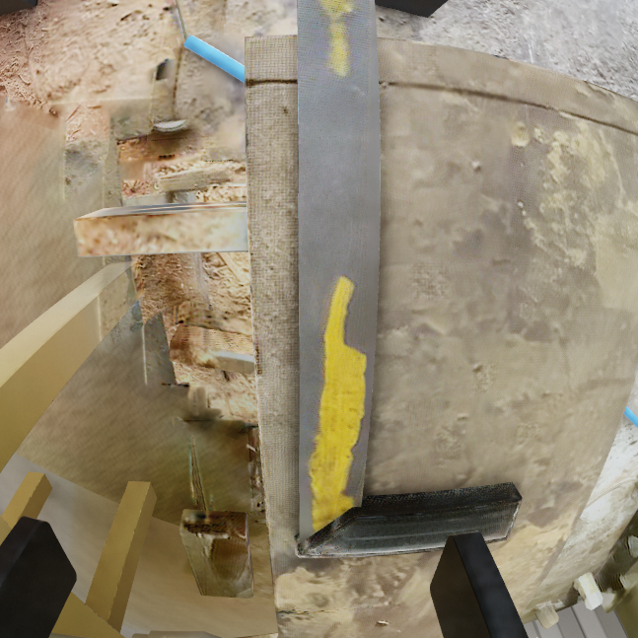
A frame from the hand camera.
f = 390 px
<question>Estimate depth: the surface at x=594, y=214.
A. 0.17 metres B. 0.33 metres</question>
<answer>A</answer>
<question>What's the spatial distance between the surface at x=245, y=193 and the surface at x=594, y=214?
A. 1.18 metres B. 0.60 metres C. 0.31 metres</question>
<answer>B</answer>
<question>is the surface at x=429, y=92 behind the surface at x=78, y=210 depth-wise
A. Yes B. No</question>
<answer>B</answer>
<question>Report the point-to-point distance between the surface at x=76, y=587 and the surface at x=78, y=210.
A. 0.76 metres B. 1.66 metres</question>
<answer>B</answer>
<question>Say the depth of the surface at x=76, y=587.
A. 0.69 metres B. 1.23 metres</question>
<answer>B</answer>
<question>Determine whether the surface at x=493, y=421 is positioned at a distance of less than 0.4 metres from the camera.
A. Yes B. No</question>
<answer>A</answer>
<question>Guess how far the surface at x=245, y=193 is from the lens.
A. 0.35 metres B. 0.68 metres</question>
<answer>B</answer>
